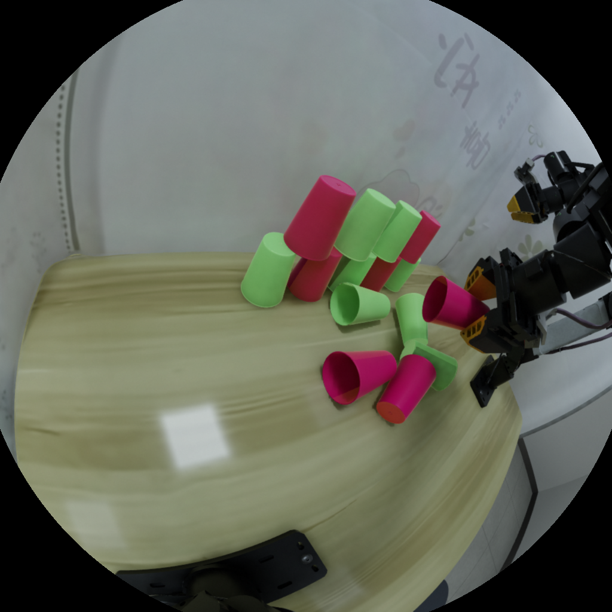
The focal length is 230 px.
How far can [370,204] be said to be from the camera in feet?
0.77

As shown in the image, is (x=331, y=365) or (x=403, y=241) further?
(x=403, y=241)

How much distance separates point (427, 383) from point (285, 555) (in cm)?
25.7

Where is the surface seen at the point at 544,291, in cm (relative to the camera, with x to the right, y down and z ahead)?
(21.8, -1.3, 12.5)

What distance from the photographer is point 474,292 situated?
23.9cm

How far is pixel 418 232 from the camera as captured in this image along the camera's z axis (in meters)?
0.32

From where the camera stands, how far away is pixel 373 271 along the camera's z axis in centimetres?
37.4

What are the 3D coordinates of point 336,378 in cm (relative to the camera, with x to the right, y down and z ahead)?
(3.8, 8.9, 26.8)

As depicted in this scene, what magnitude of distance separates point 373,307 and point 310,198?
0.17m

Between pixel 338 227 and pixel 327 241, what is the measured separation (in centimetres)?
1.9

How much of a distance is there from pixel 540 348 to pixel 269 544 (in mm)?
548

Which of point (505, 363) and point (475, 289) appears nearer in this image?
point (475, 289)

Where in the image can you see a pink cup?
[449, 296]

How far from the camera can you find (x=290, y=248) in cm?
24.6

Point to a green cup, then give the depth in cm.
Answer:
[352,306], 35.5 cm

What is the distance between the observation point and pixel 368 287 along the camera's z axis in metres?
0.39

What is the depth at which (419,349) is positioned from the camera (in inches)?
11.80

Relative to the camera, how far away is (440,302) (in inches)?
10.71
